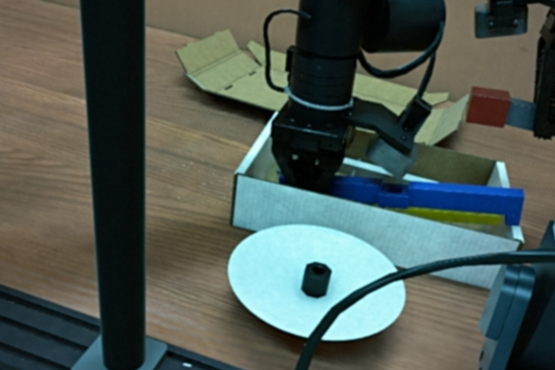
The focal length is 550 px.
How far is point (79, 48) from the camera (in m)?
0.91
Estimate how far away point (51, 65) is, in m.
0.83
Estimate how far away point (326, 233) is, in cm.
48.4
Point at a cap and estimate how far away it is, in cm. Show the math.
Pixel: (480, 108)
Endpoints: (467, 103), (508, 110)
Size in the image = sqrt((508 - 467)^2 + (110 - 103)^2) = 42 px
Real size: about 3.6 cm
Distance = focal length * real size / size in the image = 550 * 3.6 / 42 = 47.1 cm
